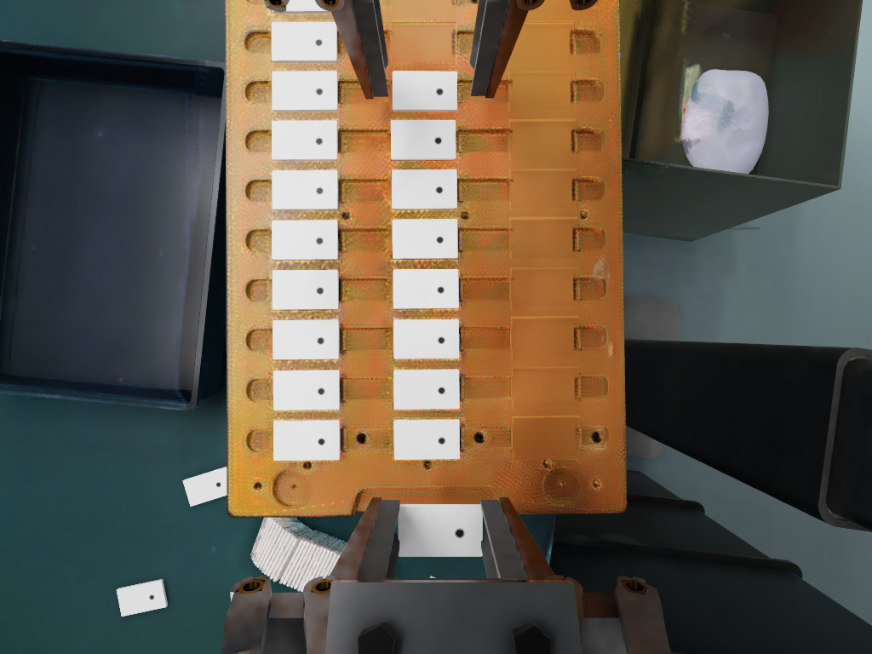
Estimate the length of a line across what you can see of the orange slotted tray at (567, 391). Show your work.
Actual size ≈ 21.4 cm
Edges: (226, 258), (623, 257)
Apparent size = √((623 − 226)² + (258 − 257)²) = 397 px
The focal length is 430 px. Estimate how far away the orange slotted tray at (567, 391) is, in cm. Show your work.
Depth = focal length × actual size / apparent size = 430 × 21.4 / 397 = 23.2 cm
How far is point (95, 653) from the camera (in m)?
0.33
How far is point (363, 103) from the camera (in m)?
0.23
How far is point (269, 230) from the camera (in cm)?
23.1
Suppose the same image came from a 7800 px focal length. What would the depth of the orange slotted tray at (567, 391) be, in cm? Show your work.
Depth = focal length × actual size / apparent size = 7800 × 21.4 / 397 = 420.5 cm
